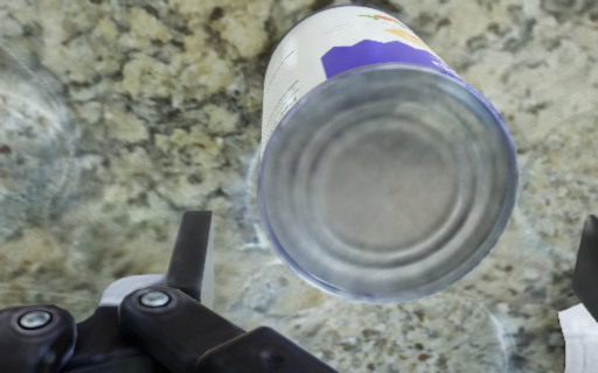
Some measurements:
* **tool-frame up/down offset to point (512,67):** 1.1 centimeters up.
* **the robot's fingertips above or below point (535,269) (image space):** Above.
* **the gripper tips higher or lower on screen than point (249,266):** Higher.
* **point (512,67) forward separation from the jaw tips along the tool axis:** 12.9 centimeters.
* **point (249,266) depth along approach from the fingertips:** 13.1 centimeters.
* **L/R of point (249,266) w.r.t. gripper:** Left.
